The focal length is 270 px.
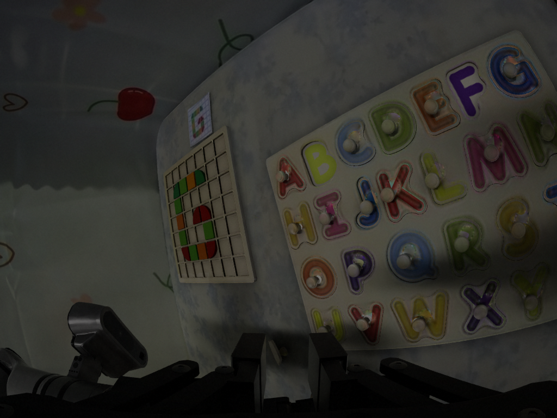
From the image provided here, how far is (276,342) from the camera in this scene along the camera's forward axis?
0.326 metres

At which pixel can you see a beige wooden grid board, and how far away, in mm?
[231, 262], 371 mm

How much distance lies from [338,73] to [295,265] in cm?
21.0

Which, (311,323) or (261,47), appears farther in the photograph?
(261,47)

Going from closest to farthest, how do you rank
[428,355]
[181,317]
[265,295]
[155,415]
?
[155,415] → [428,355] → [265,295] → [181,317]

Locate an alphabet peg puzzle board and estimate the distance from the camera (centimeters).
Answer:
[463, 73], 16.4 centimeters

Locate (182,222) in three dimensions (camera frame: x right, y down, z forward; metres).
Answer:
(-0.170, 0.024, 0.455)

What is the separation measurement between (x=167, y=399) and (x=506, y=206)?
224 mm

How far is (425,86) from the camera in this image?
18.5cm

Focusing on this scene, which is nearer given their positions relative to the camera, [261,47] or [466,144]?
[466,144]

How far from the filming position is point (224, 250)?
0.381m

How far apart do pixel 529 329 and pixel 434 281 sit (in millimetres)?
102

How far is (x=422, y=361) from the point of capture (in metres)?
0.200

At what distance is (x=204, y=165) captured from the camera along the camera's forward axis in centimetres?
40.2

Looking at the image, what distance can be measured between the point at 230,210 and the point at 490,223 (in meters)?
0.308

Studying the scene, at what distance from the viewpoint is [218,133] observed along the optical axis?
37.5 cm

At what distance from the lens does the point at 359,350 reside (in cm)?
24.5

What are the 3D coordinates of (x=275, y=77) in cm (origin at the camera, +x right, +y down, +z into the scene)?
(-0.4, -16.2, 30.3)

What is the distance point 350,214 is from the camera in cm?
24.3
